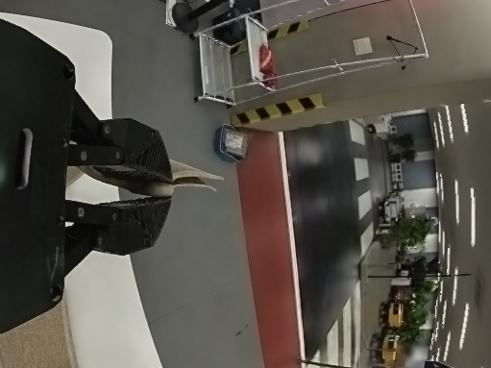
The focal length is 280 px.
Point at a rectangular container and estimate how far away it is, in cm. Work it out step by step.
Position in the image: (242, 153)
Endpoints: (230, 155), (237, 132)
Span in the image = √((237 − 230)² + (155 − 132)²) = 24 px
Physical span ≈ 19.2 cm
Depth = focal length × physical span ÷ span in the image = 280 × 19.2 ÷ 24 = 224.0 cm
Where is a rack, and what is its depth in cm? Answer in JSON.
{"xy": [211, 72], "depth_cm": 194.5}
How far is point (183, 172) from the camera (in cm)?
23.6
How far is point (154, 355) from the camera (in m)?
0.556
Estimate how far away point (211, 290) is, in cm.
187.2
